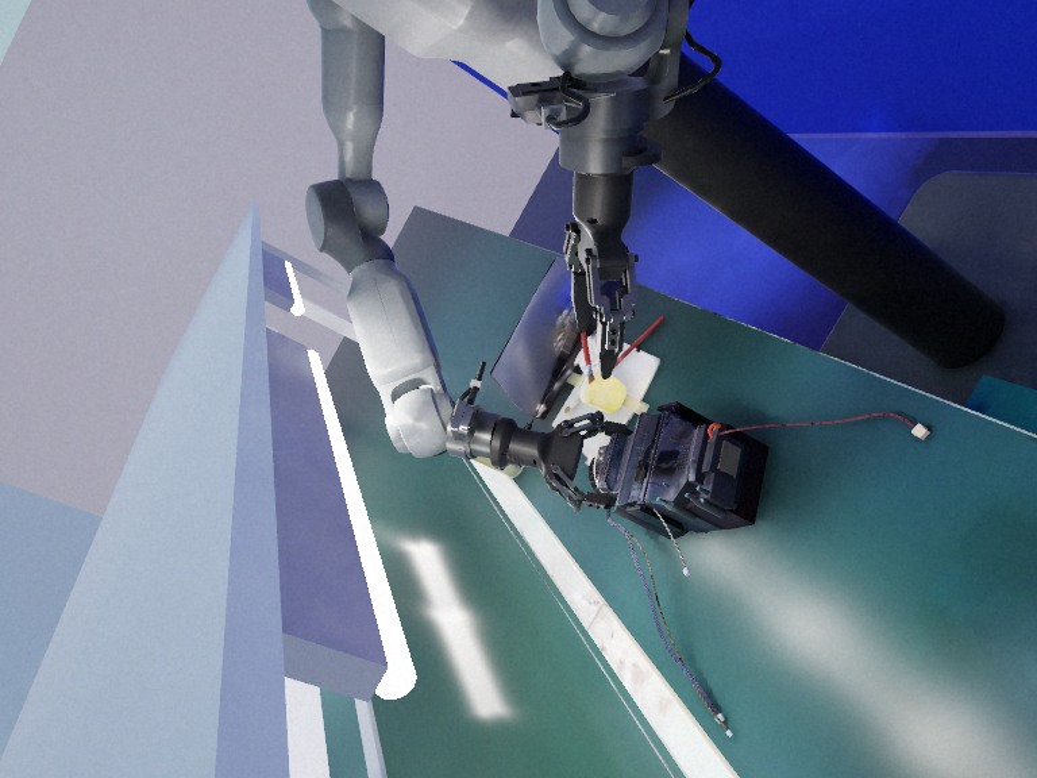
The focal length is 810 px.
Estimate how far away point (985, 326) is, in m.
1.206
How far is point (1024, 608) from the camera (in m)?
0.624
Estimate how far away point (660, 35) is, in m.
0.577
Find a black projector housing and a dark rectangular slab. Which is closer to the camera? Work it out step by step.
Black projector housing: pixel (686, 447), depth ≈ 91.8 cm
Dark rectangular slab: pixel (532, 362), depth ≈ 152.8 cm
Depths: 91.8 < 152.8
Closer to the camera: black projector housing
